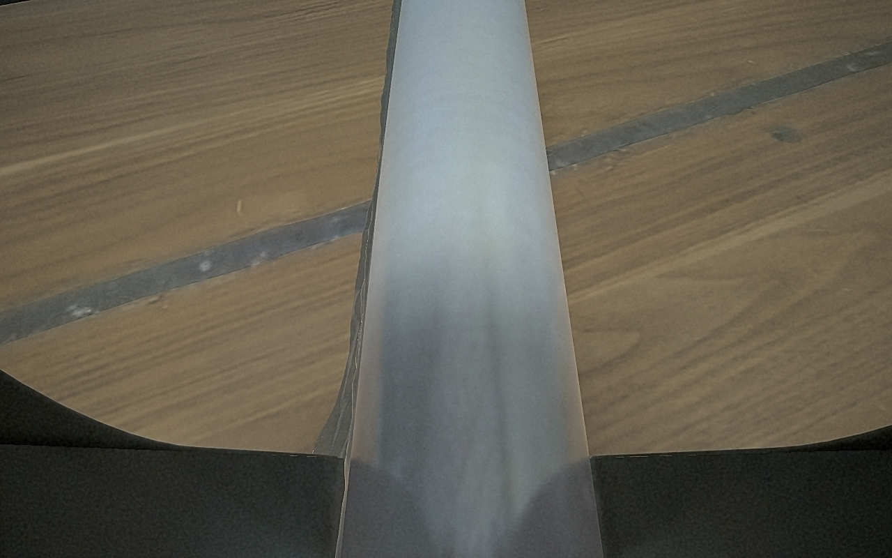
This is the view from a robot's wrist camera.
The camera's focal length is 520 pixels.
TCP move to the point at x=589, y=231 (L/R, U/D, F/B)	0.06 m right, 0.00 m up and 0.15 m forward
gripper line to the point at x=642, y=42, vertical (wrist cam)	0.09 m up
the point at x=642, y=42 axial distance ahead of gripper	0.28 m
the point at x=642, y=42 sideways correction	0.12 m right
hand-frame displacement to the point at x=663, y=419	0.08 m right, 0.05 m down and 0.08 m forward
